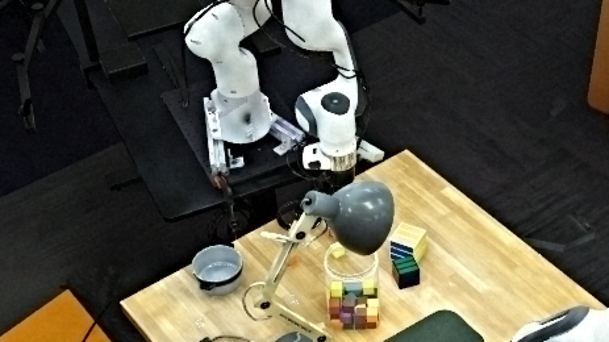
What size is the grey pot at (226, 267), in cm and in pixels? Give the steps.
True size ≈ 13.3 cm
Edge pixels: (194, 278), (243, 262)
Size in pixels = √((243 - 194)² + (278 - 262)²) = 52 px
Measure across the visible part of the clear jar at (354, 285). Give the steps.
True size ≈ 12.2 cm
Edge pixels: (325, 287), (378, 285)
Size in pixels = √((378 - 325)² + (287 - 285)²) = 53 px
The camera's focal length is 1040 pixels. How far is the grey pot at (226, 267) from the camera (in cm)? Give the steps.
Depth = focal length × true size / size in pixels = 1040 × 13.3 / 52 = 266.0 cm
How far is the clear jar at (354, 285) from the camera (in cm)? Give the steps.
Depth = focal length × true size / size in pixels = 1040 × 12.2 / 53 = 239.4 cm
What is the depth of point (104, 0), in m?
3.38
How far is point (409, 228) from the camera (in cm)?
260.6
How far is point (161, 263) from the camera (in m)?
3.70
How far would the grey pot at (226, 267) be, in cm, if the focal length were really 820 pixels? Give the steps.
Depth = focal length × true size / size in pixels = 820 × 13.3 / 52 = 209.7 cm
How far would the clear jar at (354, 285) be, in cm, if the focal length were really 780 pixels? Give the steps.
Depth = focal length × true size / size in pixels = 780 × 12.2 / 53 = 179.5 cm
